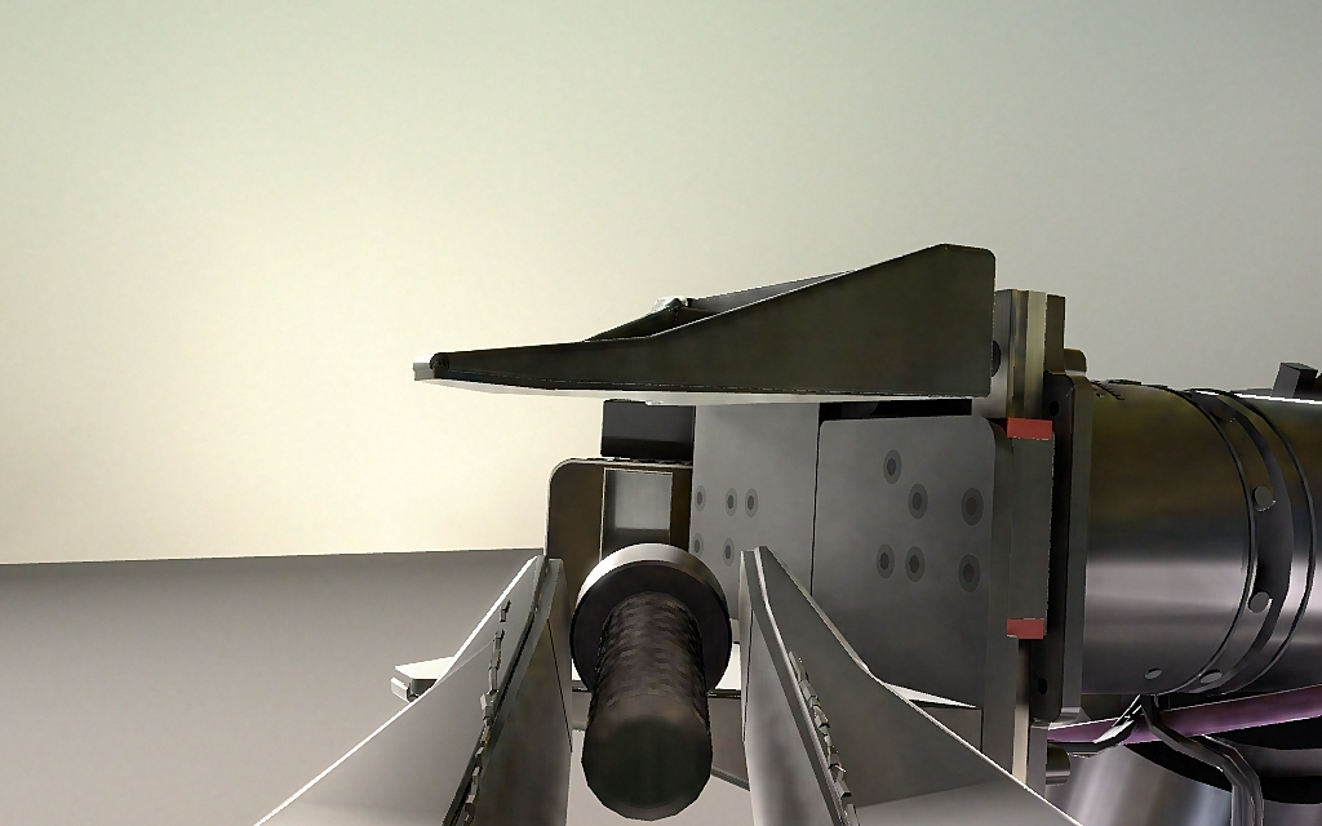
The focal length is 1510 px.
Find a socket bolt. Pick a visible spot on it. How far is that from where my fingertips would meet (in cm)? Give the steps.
Where the fingertips would meet: at (647, 538), depth ≈ 14.2 cm
Socket bolt: at (682, 631), depth ≈ 13.5 cm
Ahead = object depth - fingertip depth = 13.5 - 14.2 = -0.7 cm
Right of the fingertips ≈ 0.3 cm
Down from the fingertips ≈ 0.8 cm
Distance = √(ahead² + right² + down²) = √((-0.7)² + 0.3² + 0.8²) = 1.1 cm
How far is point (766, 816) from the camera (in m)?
0.126
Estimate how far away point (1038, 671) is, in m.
0.217
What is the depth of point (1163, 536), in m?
0.248
